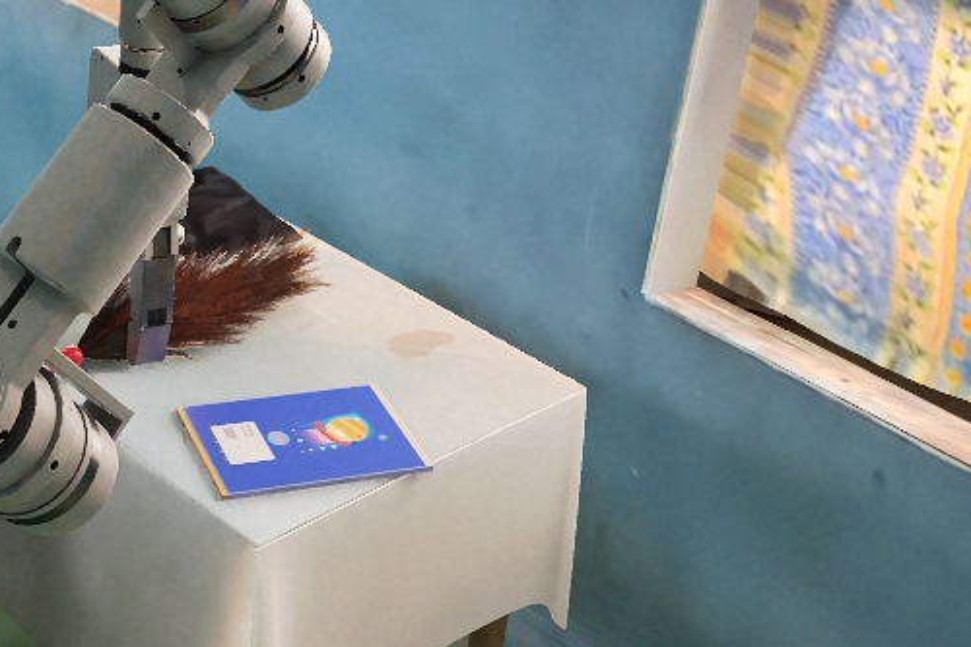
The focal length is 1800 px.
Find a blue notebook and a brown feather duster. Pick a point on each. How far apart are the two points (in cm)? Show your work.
Blue notebook: pixel (300, 428), depth ≈ 187.7 cm
Brown feather duster: pixel (202, 323), depth ≈ 196.2 cm
Offset across the image ≈ 15.8 cm
Depth offset = 196.2 - 187.7 = 8.5 cm
Total distance = sqrt(offset across the image^2 + depth offset^2) = sqrt(15.8^2 + 8.5^2) = 17.9 cm
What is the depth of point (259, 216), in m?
2.283
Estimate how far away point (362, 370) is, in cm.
200.6
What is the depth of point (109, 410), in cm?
142.3
